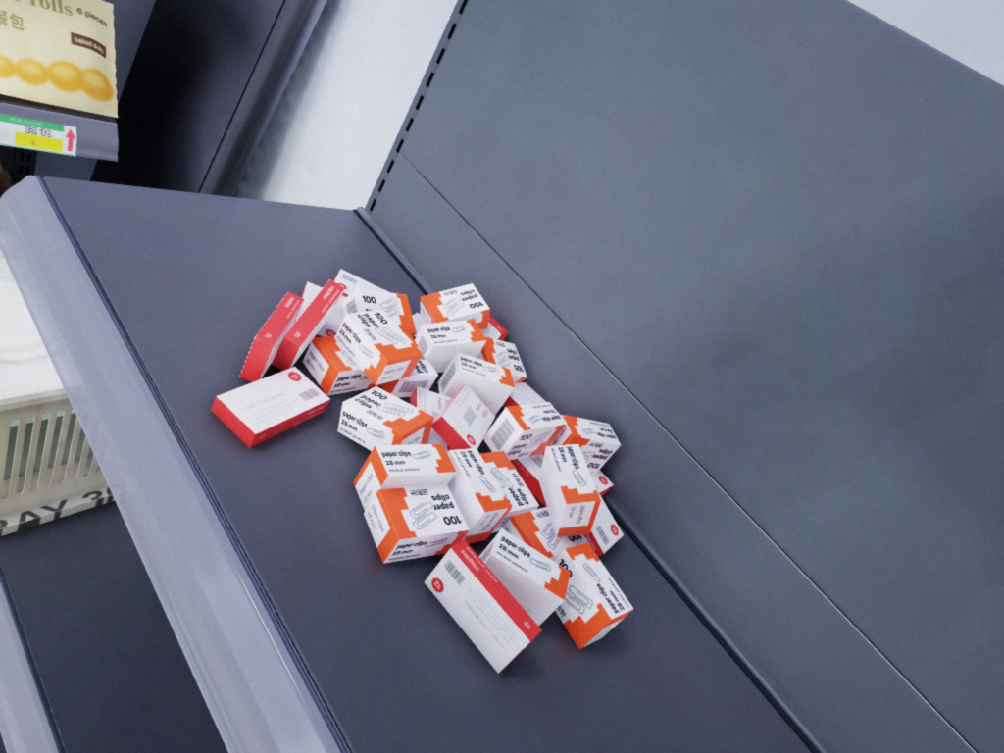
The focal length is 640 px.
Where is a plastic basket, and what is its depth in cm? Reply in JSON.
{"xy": [46, 485], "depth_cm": 71.2}
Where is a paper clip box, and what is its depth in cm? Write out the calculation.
Position in the image: (326, 361)
Edges: (309, 344), (355, 390)
Size in pixels = sqrt((355 - 309)^2 + (390 - 344)^2) = 65 px
True size: about 4.7 cm
Distance from the camera = focal length * true size / size in pixels = 640 * 4.7 / 65 = 46.3 cm
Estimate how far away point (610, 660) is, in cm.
41.6
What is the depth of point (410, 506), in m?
0.392
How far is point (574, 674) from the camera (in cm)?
39.3
